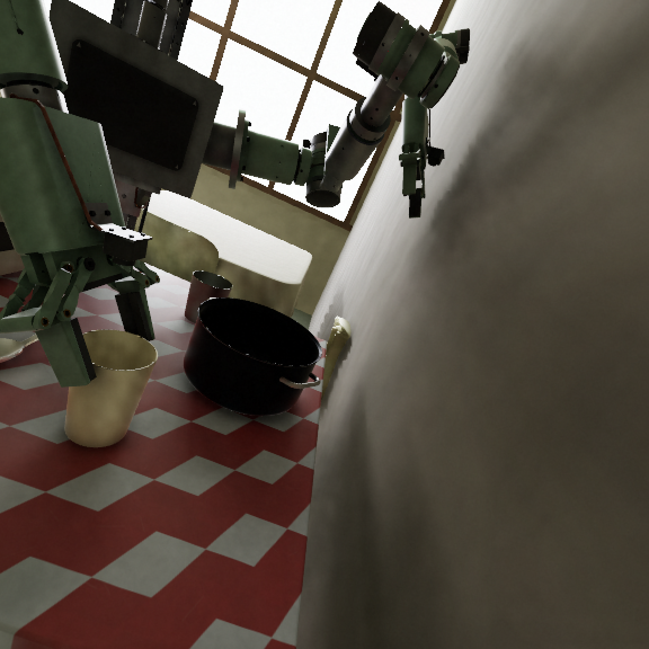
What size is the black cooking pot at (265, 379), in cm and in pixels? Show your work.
Real size ≈ 17.1 cm
Edge pixels: (189, 340), (319, 379)
Size in pixels = sqrt((319 - 189)^2 + (379 - 340)^2) = 136 px
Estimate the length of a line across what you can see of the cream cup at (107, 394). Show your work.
Real size ≈ 10.6 cm
Edge pixels: (94, 447), (123, 331)
Size in pixels = sqrt((123 - 94)^2 + (447 - 331)^2) = 120 px
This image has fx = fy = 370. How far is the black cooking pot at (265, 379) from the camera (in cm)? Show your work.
Distance from the camera = focal length * real size / size in pixels = 370 * 17.1 / 136 = 46.5 cm
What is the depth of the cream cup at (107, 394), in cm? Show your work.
Distance from the camera = focal length * real size / size in pixels = 370 * 10.6 / 120 = 32.7 cm
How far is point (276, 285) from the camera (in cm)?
130.1
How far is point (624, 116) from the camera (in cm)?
29.5
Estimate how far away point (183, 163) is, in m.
0.736
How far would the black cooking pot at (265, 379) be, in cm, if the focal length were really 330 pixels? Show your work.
Distance from the camera = focal length * real size / size in pixels = 330 * 17.1 / 136 = 41.5 cm
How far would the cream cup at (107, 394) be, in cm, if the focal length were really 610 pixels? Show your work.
Distance from the camera = focal length * real size / size in pixels = 610 * 10.6 / 120 = 53.9 cm
